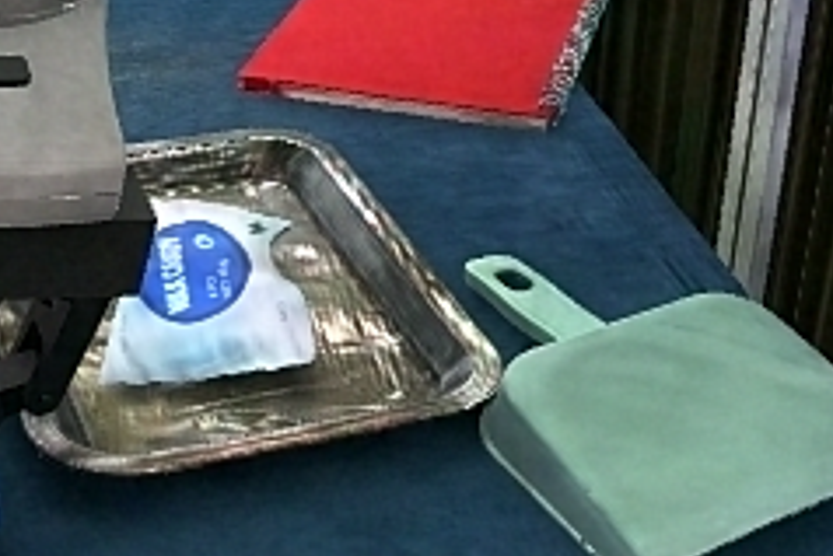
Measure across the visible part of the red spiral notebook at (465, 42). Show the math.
Real size ≈ 18.0 cm
Endpoints: (283, 19), (584, 57)
Apparent size = sqrt((584 - 283)^2 + (57 - 19)^2) = 303 px
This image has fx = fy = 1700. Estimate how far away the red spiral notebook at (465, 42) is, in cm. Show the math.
Distance from the camera = focal length * real size / apparent size = 1700 * 18.0 / 303 = 101.0 cm
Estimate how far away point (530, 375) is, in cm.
65.2
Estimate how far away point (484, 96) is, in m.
0.922
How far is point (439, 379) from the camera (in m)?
0.689
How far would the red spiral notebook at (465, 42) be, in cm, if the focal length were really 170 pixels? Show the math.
Distance from the camera = focal length * real size / apparent size = 170 * 18.0 / 303 = 10.1 cm
